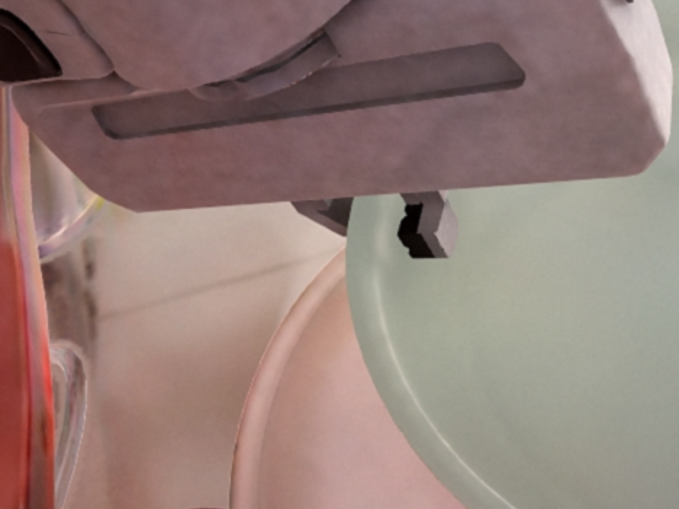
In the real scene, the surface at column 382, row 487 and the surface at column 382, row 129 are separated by 179 mm, point to point.
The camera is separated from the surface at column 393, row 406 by 235 mm.
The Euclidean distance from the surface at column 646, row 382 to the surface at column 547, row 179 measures 105 mm.
